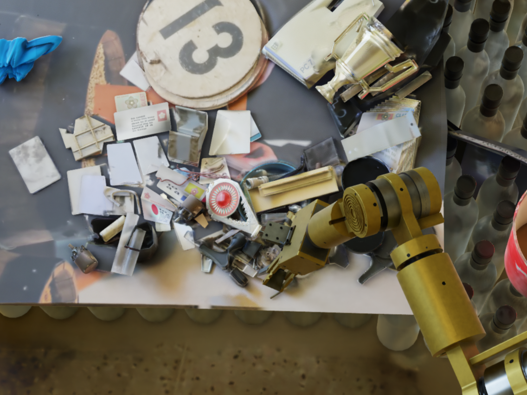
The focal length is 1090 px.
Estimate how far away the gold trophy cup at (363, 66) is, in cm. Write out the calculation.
Real size ≈ 14.1 cm
Opposite edges: (328, 101), (394, 36)
Size in the image = √((394 − 328)² + (101 − 36)²) = 93 px
Distance = focal length × real size / size in the image = 1090 × 14.1 / 93 = 165.3 cm
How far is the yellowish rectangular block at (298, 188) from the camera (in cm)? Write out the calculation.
Real size ≈ 13.4 cm
Opposite edges: (252, 201), (335, 178)
Size in the image = √((335 − 252)² + (201 − 178)²) = 86 px
Distance = focal length × real size / size in the image = 1090 × 13.4 / 86 = 169.8 cm
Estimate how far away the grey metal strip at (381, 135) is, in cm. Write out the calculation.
Real size ≈ 11.8 cm
Opposite edges: (344, 151), (416, 122)
Size in the image = √((416 − 344)² + (151 − 122)²) = 78 px
Distance = focal length × real size / size in the image = 1090 × 11.8 / 78 = 164.9 cm
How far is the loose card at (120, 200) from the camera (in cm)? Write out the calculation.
Real size ≈ 4.6 cm
Opposite edges: (105, 200), (134, 200)
Size in the image = 134 − 105 = 29 px
Distance = focal length × real size / size in the image = 1090 × 4.6 / 29 = 172.9 cm
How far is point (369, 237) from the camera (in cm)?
165.6
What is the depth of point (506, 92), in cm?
189.4
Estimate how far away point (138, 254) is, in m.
1.672
